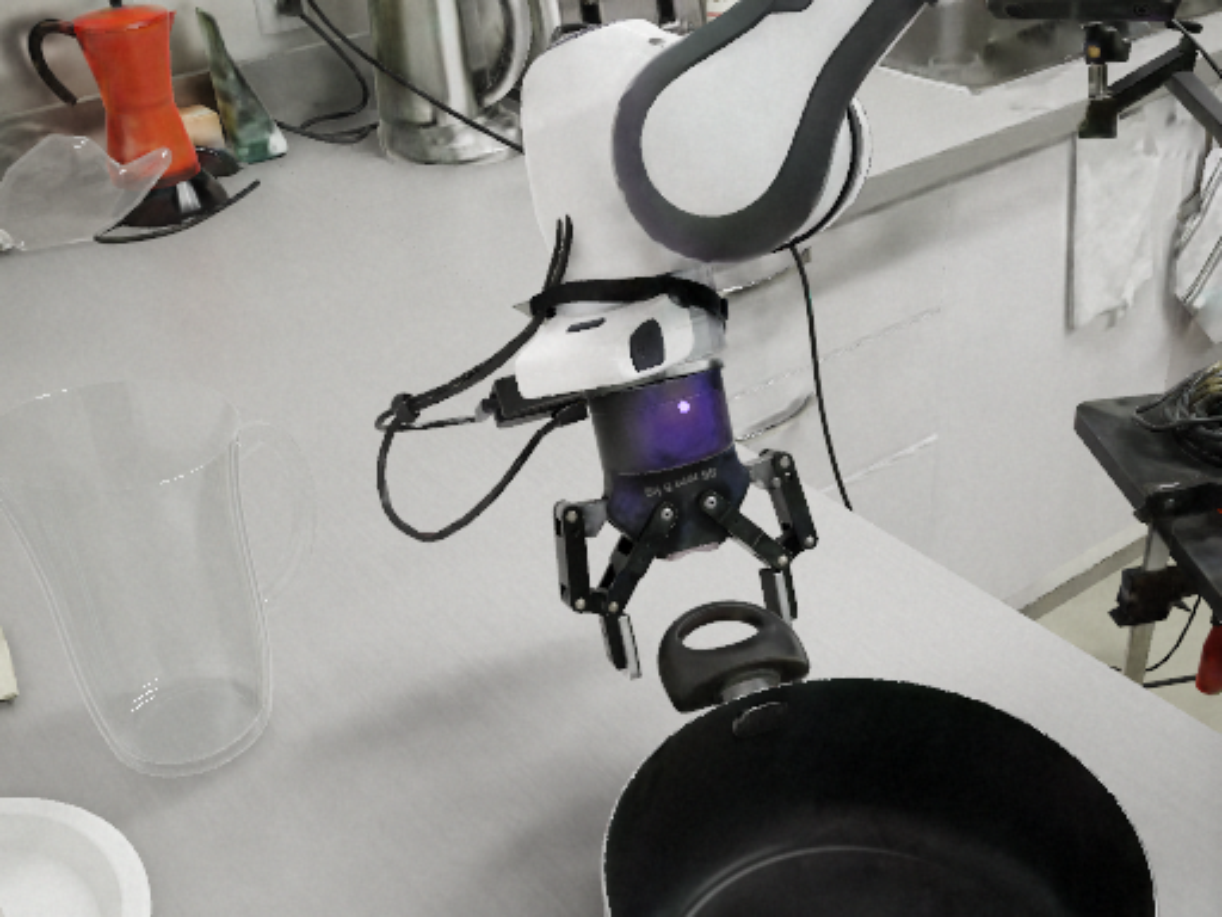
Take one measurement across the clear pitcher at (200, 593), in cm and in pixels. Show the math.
Physical size ≈ 22.8 cm
Endpoints: (109, 382), (260, 732)
Size in pixels = √((260 − 109)² + (732 − 382)²) = 381 px
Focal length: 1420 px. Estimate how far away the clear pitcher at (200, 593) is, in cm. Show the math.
Depth = focal length × physical size / size in pixels = 1420 × 22.8 / 381 = 85.0 cm
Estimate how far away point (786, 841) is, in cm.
77.9
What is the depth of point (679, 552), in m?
0.779
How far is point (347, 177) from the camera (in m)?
1.713
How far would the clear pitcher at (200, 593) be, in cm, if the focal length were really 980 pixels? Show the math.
Depth = focal length × physical size / size in pixels = 980 × 22.8 / 381 = 58.6 cm
